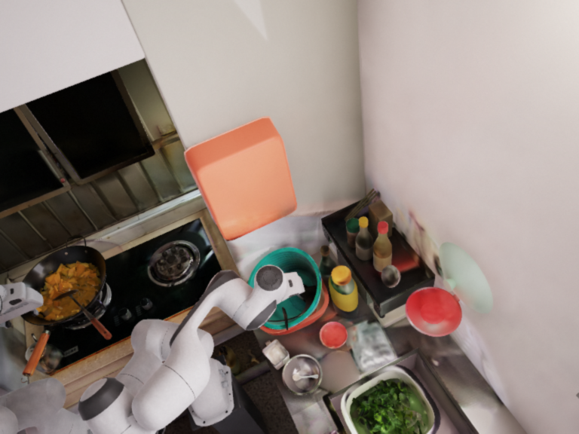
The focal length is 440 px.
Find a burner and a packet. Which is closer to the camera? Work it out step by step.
Burner: at (175, 261), depth ≈ 188.7 cm
Packet: at (365, 358), depth ≈ 146.9 cm
Comparison: 146.9 < 188.7
Closer to the camera: packet
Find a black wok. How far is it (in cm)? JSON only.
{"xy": [37, 276], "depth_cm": 180.5}
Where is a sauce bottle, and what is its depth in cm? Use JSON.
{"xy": [365, 241], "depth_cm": 142.3}
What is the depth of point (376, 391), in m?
1.436
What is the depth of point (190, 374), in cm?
98.7
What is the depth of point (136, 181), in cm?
191.6
